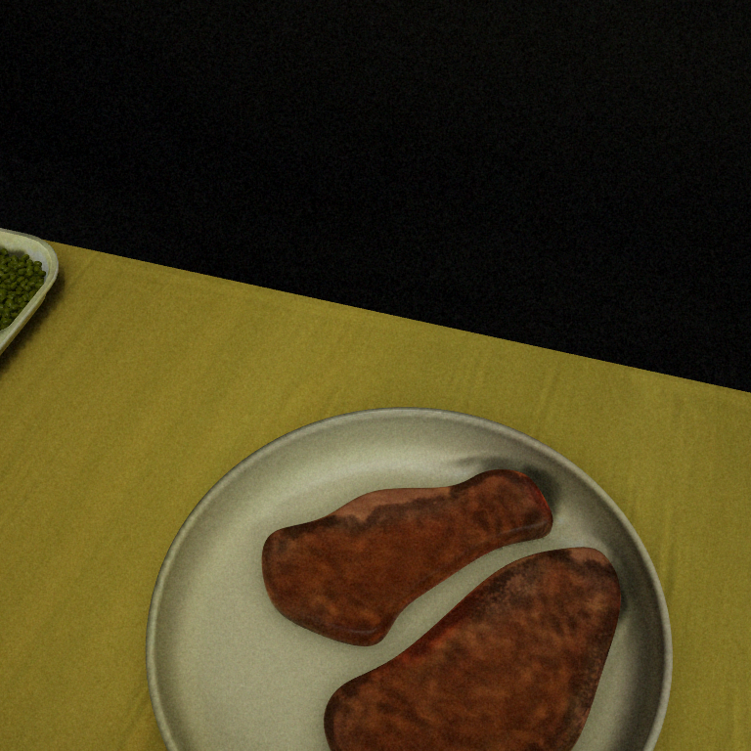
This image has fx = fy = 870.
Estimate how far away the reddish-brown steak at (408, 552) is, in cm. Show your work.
True size ≈ 12.8 cm
Edges: (275, 608), (543, 497)
Apparent size = √((543 − 275)² + (608 − 497)²) = 290 px
Depth = focal length × true size ÷ apparent size = 870 × 12.8 ÷ 290 = 38.4 cm
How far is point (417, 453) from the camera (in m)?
0.422
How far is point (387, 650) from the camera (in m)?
0.361
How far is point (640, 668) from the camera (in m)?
0.344
